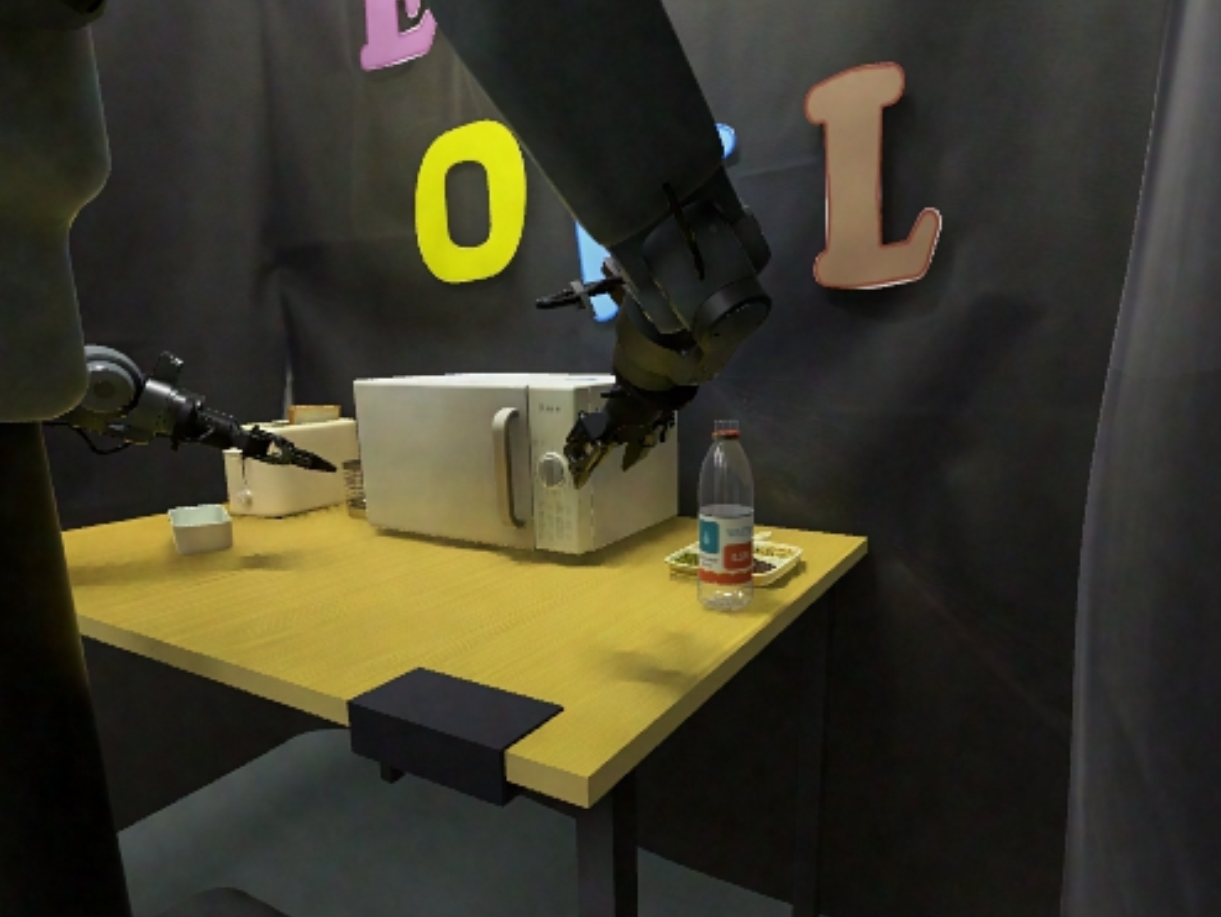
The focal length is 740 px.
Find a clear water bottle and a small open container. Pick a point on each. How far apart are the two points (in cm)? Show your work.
Clear water bottle: at (718, 520), depth ≈ 84.3 cm
Small open container: at (213, 527), depth ≈ 110.3 cm
Difference across the image ≈ 74.3 cm
Depth difference = 110.3 − 84.3 = 26.0 cm
Distance = √(difference across the image² + depth difference²) = √(74.3² + 26.0²) = 78.7 cm
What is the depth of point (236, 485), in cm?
132.8
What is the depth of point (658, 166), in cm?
41.0
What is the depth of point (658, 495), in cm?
122.9
